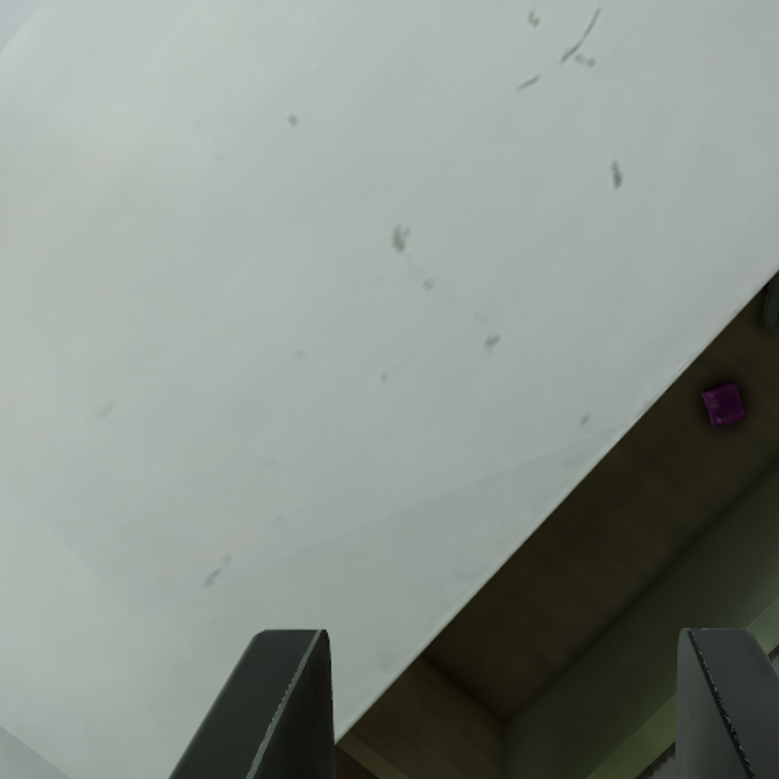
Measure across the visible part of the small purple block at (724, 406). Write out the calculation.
Actual size ≈ 2.4 cm
Opposite edges: (718, 385), (730, 423)
Apparent size = √((730 - 718)² + (423 - 385)²) = 40 px
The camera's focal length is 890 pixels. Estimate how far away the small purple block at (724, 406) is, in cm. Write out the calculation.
Distance from the camera = focal length · actual size / apparent size = 890 · 2.4 / 40 = 53.4 cm
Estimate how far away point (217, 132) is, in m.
0.285
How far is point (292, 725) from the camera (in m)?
0.070
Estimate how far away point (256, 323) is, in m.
0.296
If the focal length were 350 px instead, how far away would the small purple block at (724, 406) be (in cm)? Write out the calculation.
Distance from the camera = focal length · actual size / apparent size = 350 · 2.4 / 40 = 21.0 cm
